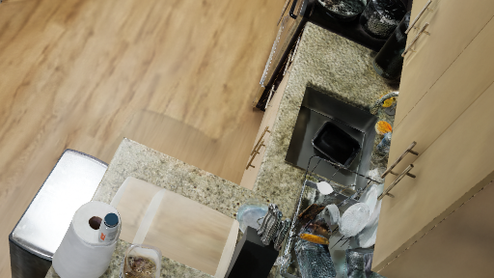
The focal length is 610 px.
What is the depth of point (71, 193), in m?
2.49
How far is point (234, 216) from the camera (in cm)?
242.5
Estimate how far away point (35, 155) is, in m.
3.24
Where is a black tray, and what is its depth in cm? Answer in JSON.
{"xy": [333, 145], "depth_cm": 296.7}
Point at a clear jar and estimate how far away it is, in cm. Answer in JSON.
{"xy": [134, 254], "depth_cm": 203.3}
